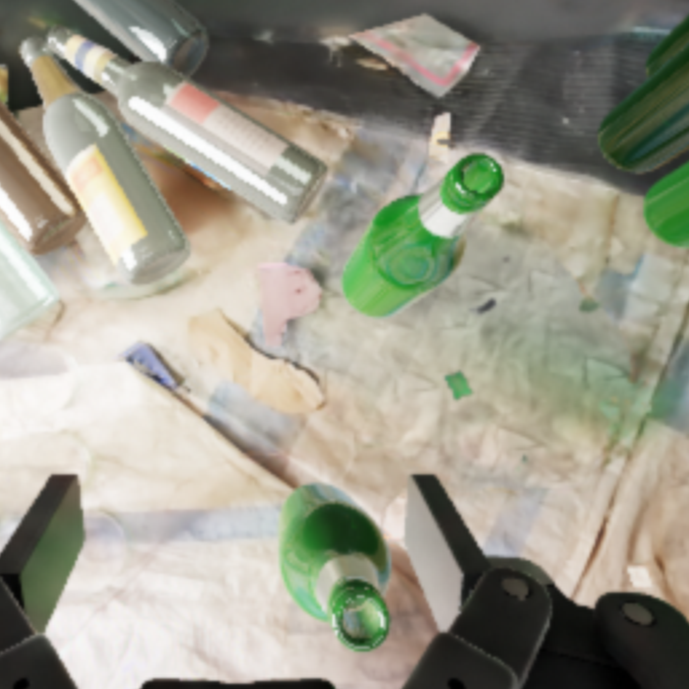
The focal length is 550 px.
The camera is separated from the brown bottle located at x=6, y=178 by 0.425 metres.
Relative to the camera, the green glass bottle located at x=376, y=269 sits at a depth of 0.406 metres.
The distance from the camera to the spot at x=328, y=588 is 0.285 metres.
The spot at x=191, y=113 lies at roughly 0.468 metres from the camera.
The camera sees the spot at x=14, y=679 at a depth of 0.072 metres.
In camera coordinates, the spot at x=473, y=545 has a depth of 0.125 metres.
